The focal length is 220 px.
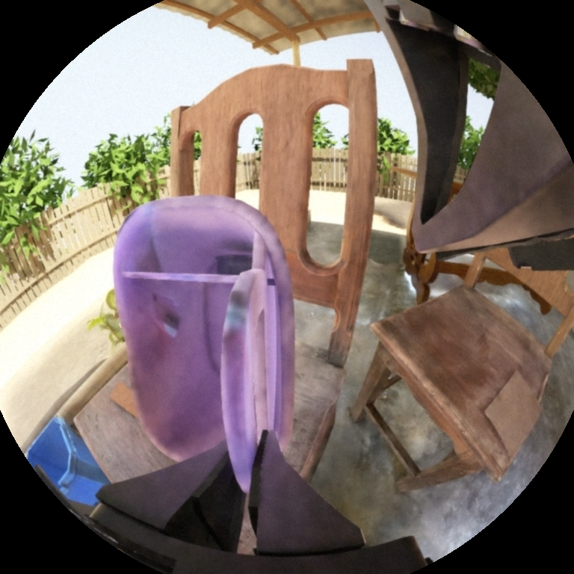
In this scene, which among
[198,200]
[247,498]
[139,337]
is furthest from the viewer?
[247,498]

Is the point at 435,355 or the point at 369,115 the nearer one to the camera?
the point at 369,115

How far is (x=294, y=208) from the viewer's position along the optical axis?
0.291m

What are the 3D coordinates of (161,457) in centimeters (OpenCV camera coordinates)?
(-19.3, 26.1, 21.6)

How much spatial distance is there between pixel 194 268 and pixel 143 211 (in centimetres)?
12.0

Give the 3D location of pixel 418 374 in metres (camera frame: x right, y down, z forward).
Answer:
(0.243, 0.163, 0.324)

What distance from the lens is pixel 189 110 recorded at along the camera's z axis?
11.62 inches

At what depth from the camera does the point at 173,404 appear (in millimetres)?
171

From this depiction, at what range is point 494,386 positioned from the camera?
0.249 m

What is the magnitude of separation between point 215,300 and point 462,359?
47.5cm

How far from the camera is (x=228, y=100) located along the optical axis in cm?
26.1

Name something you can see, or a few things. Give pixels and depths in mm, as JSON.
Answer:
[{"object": "wooden chair", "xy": [282, 204], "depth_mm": 297}]

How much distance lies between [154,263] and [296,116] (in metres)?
0.265

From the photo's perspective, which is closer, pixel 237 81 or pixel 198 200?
pixel 198 200

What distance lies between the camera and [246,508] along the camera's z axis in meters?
0.168

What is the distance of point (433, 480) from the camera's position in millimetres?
283

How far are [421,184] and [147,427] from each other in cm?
23.0

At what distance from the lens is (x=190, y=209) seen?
119 millimetres
